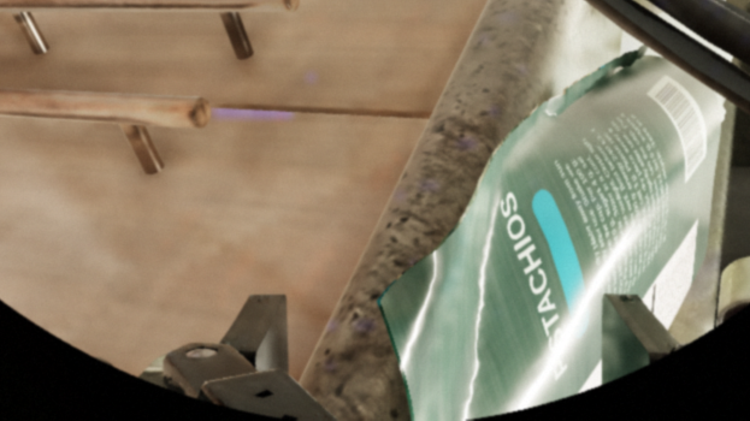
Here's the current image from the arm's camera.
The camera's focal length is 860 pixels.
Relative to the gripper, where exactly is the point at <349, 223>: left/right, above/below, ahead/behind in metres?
Left by 0.029 metres / up by 0.001 metres / forward by 0.118 metres
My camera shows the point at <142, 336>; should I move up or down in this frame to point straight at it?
Down
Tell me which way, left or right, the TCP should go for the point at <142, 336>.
Left
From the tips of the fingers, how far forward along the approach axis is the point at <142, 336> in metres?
0.093 metres
